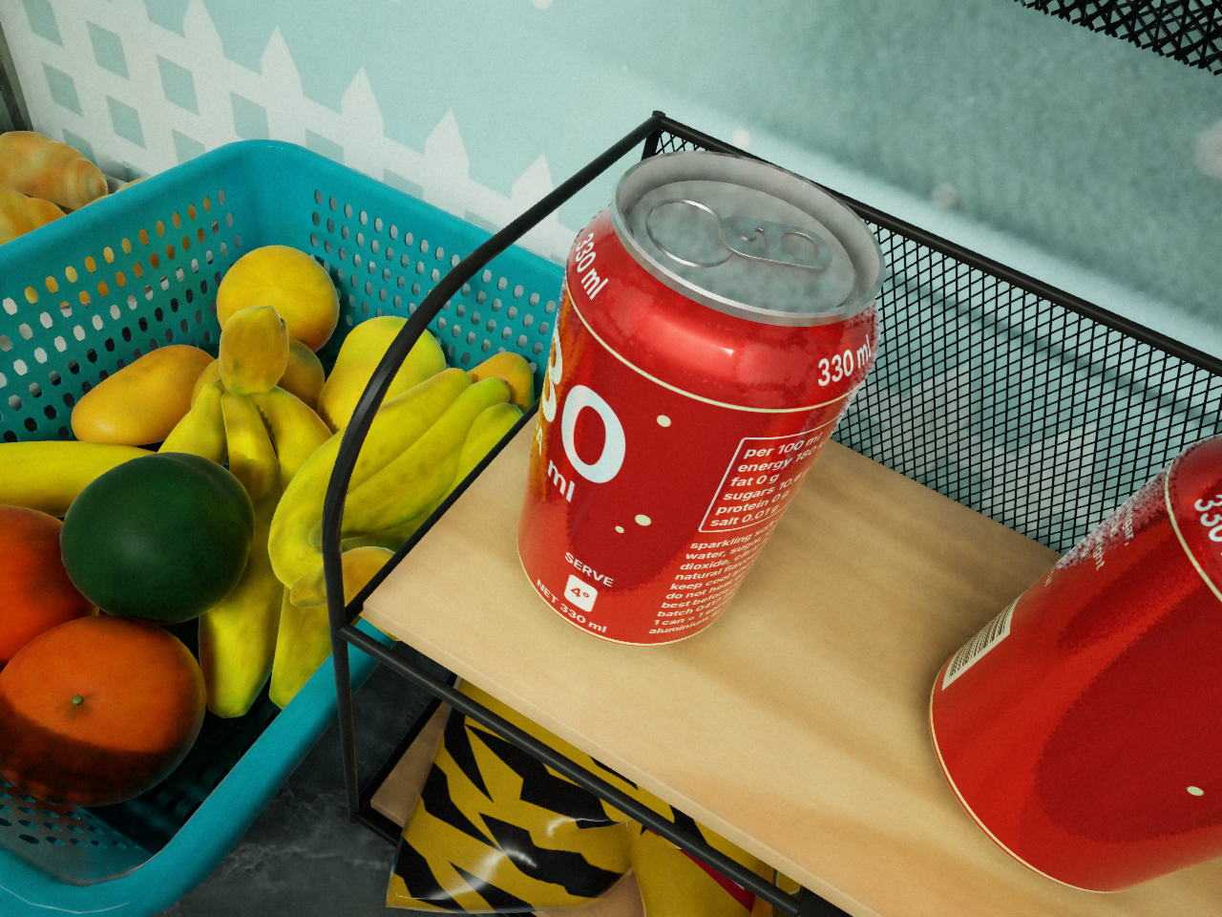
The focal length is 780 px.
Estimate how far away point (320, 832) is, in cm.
32.2
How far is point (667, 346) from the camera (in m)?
0.14
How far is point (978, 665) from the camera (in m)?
0.20
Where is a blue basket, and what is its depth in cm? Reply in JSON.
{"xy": [281, 182], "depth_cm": 46.3}
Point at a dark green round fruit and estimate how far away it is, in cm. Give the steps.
Position in the image: (180, 508)
Endpoints: (136, 617), (178, 451)
Size in the image = √((178 - 136)² + (617 - 451)²) = 171 px
Physical size ≈ 6.7 cm
Depth = focal length × physical size / size in the image = 780 × 6.7 / 171 = 30.6 cm
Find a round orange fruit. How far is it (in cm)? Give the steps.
Position in the image: (98, 738)
Endpoints: (103, 615), (103, 805)
Size in the image = 805 - 615 = 190 px
Physical size ≈ 6.8 cm
Depth = focal length × physical size / size in the image = 780 × 6.8 / 190 = 27.9 cm
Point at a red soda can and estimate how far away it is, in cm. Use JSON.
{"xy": [693, 370], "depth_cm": 13.8}
